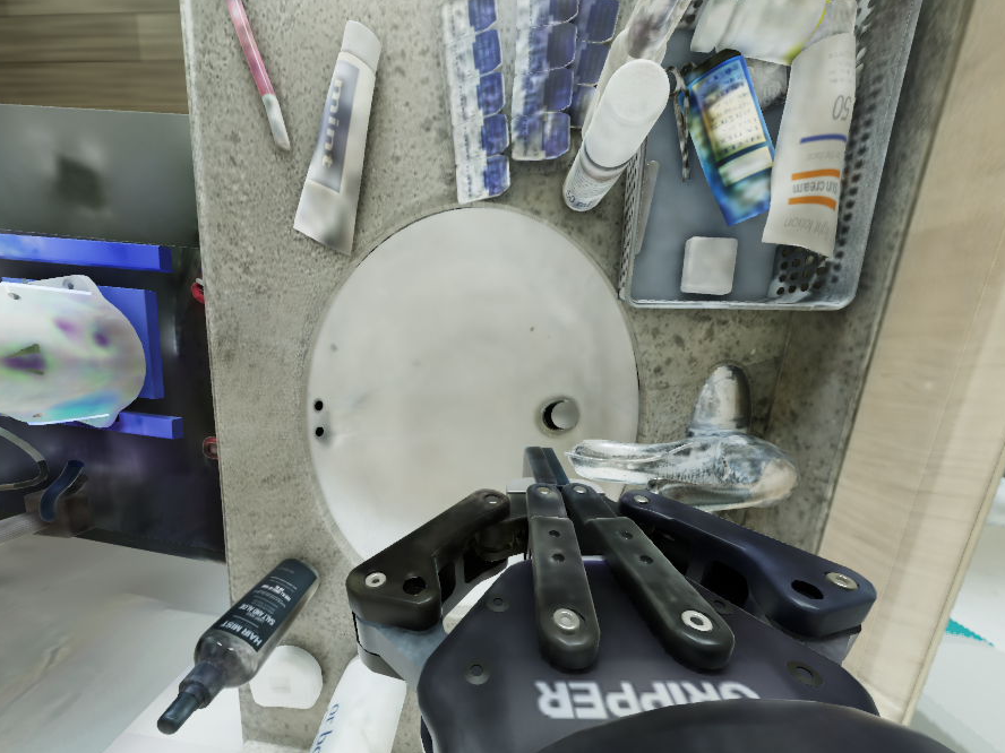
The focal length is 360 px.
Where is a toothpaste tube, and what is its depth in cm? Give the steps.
Pixel: (331, 218)
Endpoints: (314, 148), (364, 156)
Apparent span = √((364 - 314)² + (156 - 148)²) = 51 px
Real span ≈ 4.2 cm
Depth = focal length × real span / apparent span = 360 × 4.2 / 51 = 29.6 cm
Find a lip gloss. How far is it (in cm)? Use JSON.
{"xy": [240, 25], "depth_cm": 30.3}
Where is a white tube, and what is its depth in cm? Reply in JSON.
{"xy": [793, 211], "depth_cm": 25.1}
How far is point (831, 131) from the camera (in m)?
0.245
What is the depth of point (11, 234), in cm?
48.0
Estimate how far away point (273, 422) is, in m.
0.385
